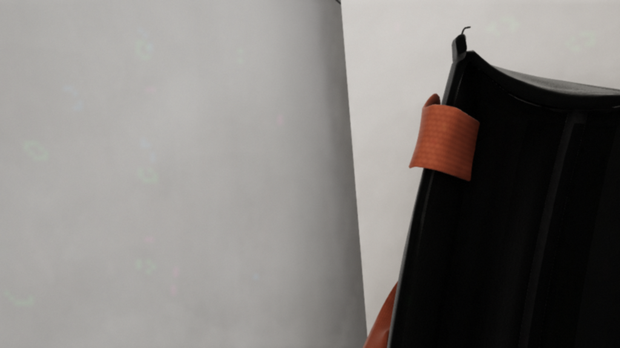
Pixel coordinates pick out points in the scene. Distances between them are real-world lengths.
Q: Now find how far pixel (179,234) is from pixel (449,311).
A: 5.8 in
Q: Seen from the camera, which is farther off, pixel (179,234) or pixel (525,308)?
A: pixel (179,234)
Q: How much distance lies between pixel (486,151) and pixel (525,308), point to point?
A: 3.0 in
